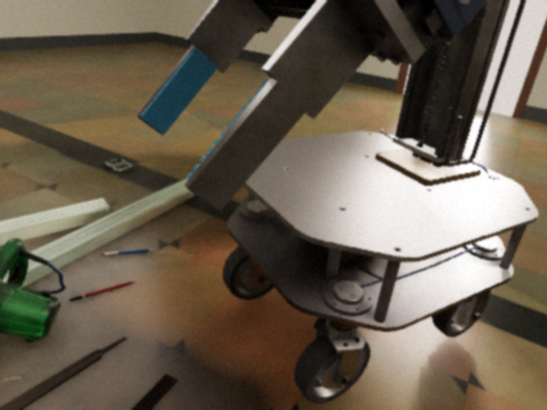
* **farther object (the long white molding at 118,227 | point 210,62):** long white molding at 118,227
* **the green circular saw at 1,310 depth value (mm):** 887
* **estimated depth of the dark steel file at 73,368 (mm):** 895
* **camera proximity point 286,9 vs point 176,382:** point 286,9
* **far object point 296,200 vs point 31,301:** point 31,301
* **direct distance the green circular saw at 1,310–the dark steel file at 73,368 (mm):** 187
